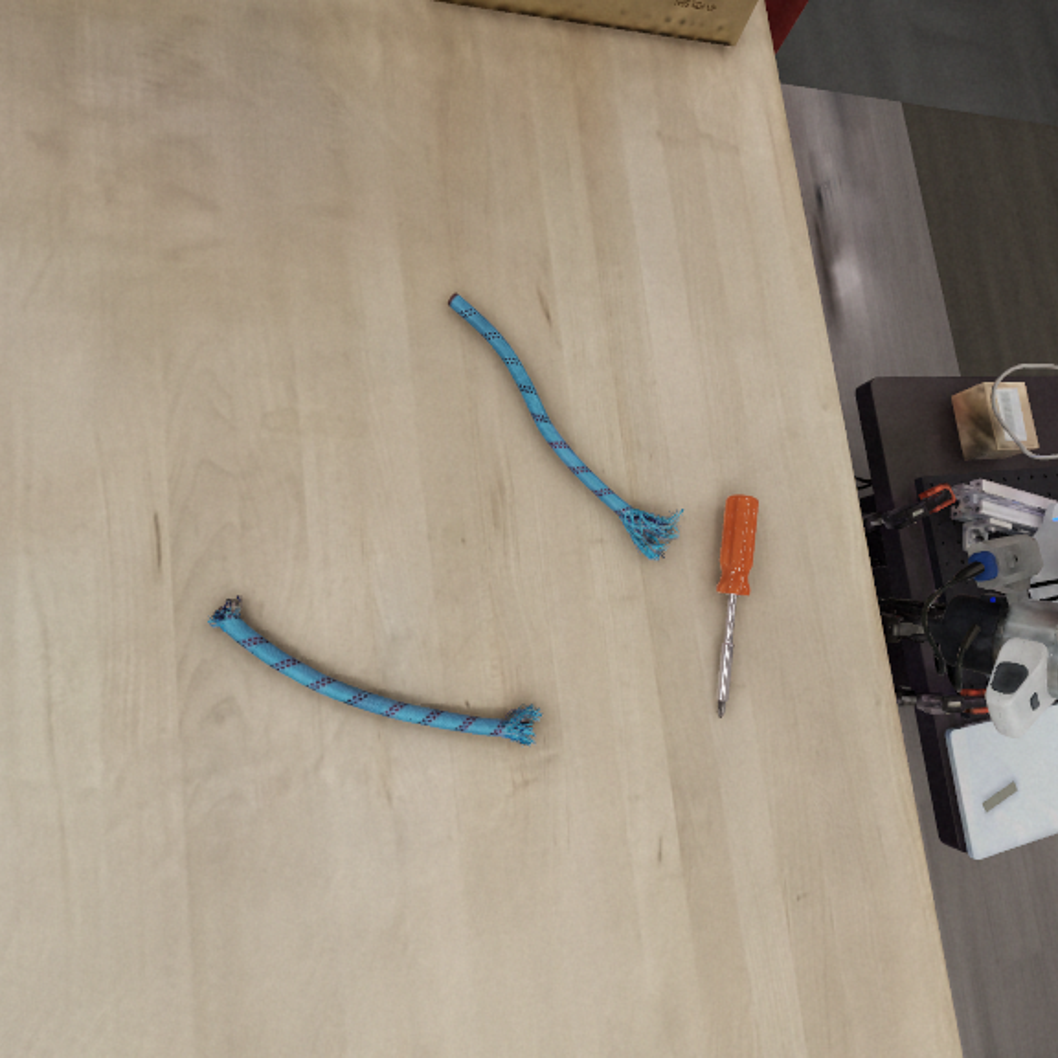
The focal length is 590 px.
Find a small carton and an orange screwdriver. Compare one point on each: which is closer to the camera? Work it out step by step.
Small carton: pixel (981, 438), depth ≈ 77.5 cm
Orange screwdriver: pixel (739, 513), depth ≈ 50.4 cm
Comparison: 50.4 < 77.5
Answer: orange screwdriver
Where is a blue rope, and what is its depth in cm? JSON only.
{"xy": [228, 612], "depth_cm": 40.3}
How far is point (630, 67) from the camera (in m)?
0.585
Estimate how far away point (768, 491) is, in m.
0.554
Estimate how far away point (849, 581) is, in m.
0.564
